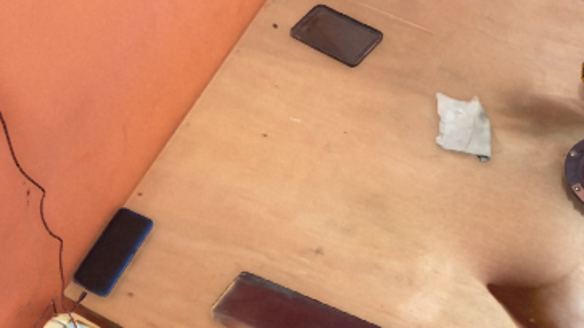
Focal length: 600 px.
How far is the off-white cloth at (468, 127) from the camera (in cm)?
108.2
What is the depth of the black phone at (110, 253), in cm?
107.0
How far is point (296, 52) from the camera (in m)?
1.303
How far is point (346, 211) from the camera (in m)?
1.067
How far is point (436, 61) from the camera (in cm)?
123.9
